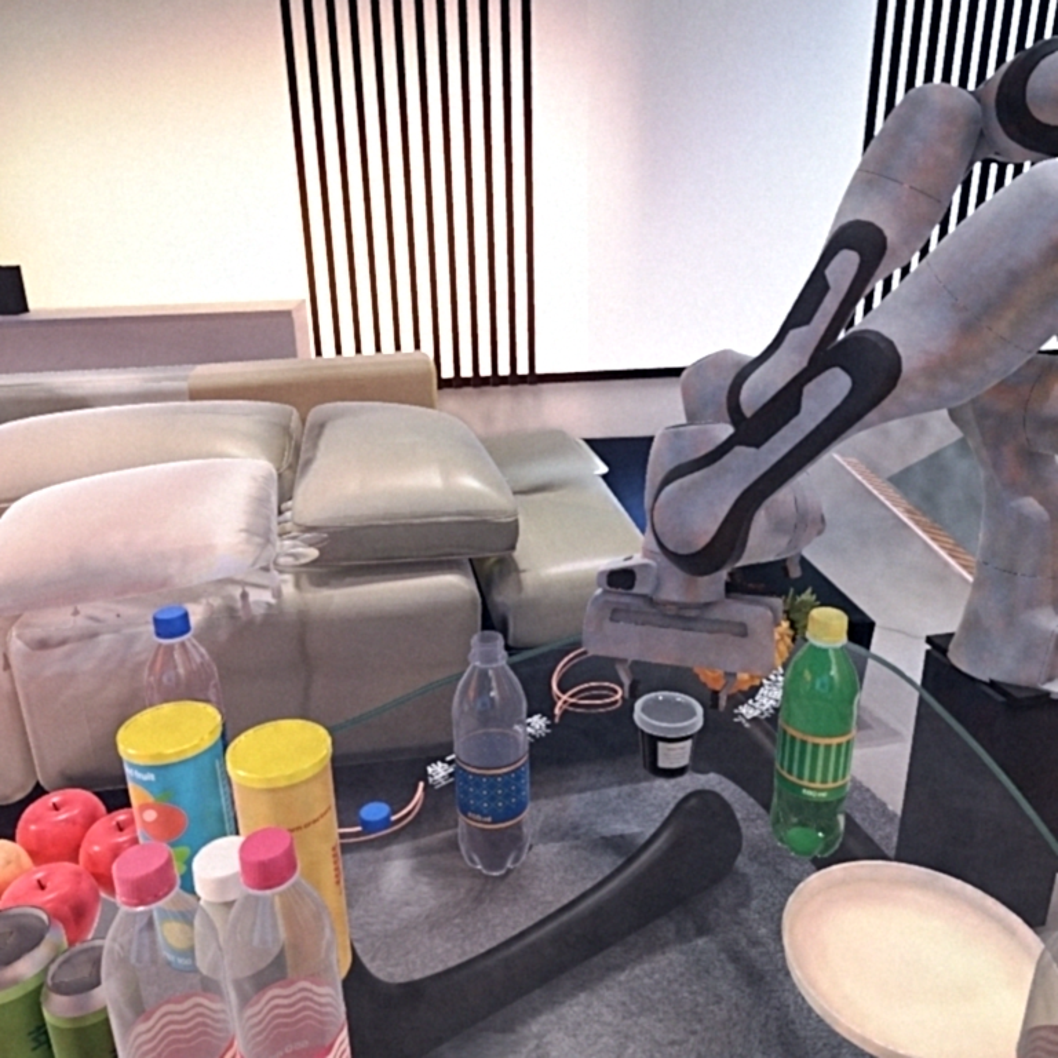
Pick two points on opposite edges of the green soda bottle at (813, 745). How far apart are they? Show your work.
True span ≈ 6.3 cm
Endpoints: (777, 742), (853, 750)
Span in pixels = √((853 − 777)² + (750 − 742)²) = 76 px
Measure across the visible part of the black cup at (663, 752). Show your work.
True span ≈ 5.3 cm
Endpoints: (640, 751), (692, 755)
Span in pixels = √((692 − 640)² + (755 − 751)²) = 52 px
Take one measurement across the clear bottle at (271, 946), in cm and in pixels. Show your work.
True span ≈ 6.2 cm
Endpoints: (221, 952), (335, 939)
Span in pixels = √((335 − 221)² + (952 − 939)²) = 115 px
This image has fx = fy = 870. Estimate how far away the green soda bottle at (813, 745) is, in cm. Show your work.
Depth = focal length × true span / span in pixels = 870 × 6.3 / 76 = 72.1 cm
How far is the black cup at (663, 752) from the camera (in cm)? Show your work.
Depth = focal length × true span / span in pixels = 870 × 5.3 / 52 = 88.7 cm
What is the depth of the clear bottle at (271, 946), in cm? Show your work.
Depth = focal length × true span / span in pixels = 870 × 6.2 / 115 = 46.9 cm
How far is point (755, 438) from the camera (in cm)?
70.4
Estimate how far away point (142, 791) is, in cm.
62.1
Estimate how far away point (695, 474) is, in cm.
74.0
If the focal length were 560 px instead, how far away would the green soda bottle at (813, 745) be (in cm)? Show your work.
Depth = focal length × true span / span in pixels = 560 × 6.3 / 76 = 46.4 cm
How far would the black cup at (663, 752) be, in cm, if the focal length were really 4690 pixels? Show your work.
Depth = focal length × true span / span in pixels = 4690 × 5.3 / 52 = 478.0 cm
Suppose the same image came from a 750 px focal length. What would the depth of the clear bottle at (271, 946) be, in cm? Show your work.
Depth = focal length × true span / span in pixels = 750 × 6.2 / 115 = 40.4 cm
